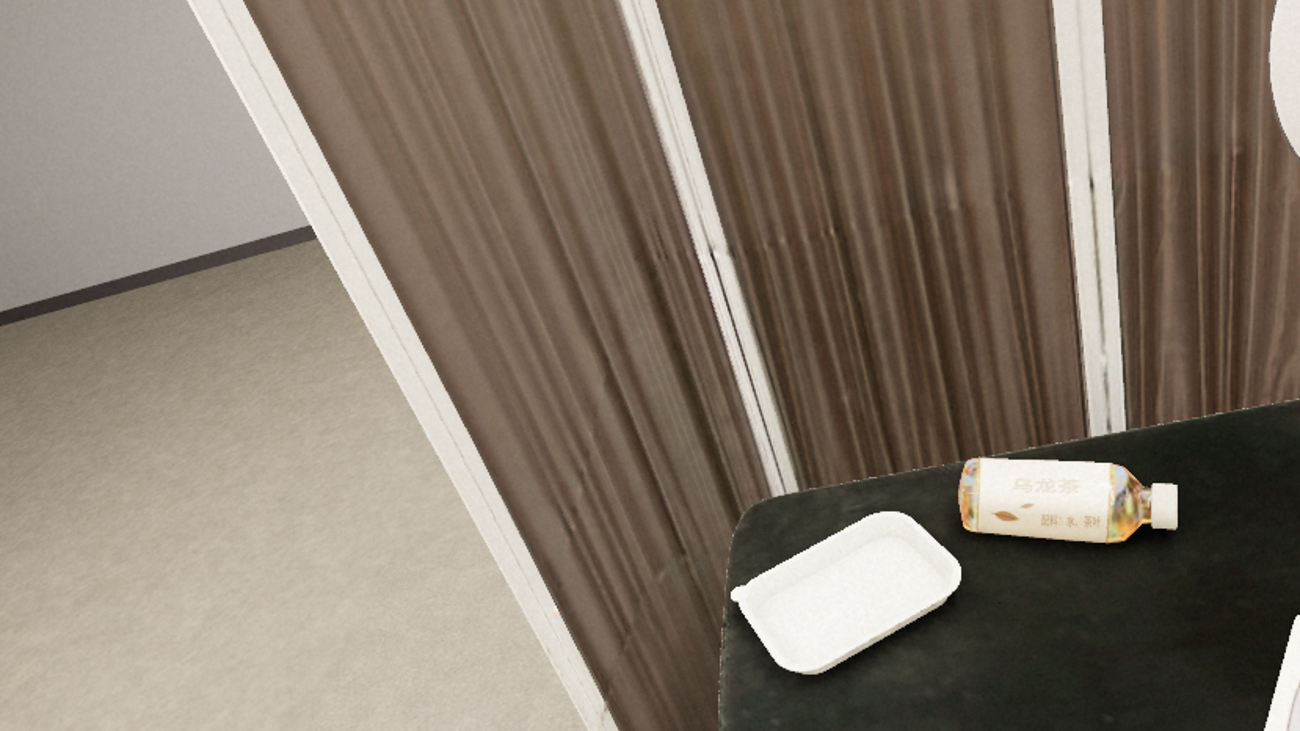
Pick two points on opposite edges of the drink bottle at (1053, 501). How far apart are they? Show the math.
True size ≈ 7.0 cm
Edges: (1052, 537), (1056, 461)
Apparent size = √((1056 − 1052)² + (537 − 461)²) = 76 px
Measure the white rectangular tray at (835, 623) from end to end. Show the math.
True size ≈ 19.2 cm
Edges: (761, 639), (939, 543)
Apparent size = √((939 − 761)² + (639 − 543)²) = 202 px
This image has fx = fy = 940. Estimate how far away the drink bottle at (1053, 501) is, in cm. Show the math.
Depth = focal length × true size ÷ apparent size = 940 × 7.0 ÷ 76 = 86.6 cm
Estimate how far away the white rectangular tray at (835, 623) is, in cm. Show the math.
Depth = focal length × true size ÷ apparent size = 940 × 19.2 ÷ 202 = 89.3 cm
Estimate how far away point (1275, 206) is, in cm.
134.1
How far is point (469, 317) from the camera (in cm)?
103.5
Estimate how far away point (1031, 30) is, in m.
1.19
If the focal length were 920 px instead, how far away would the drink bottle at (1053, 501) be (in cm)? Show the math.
Depth = focal length × true size ÷ apparent size = 920 × 7.0 ÷ 76 = 84.7 cm
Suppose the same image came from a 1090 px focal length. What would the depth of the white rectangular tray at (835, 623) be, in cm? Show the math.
Depth = focal length × true size ÷ apparent size = 1090 × 19.2 ÷ 202 = 103.6 cm
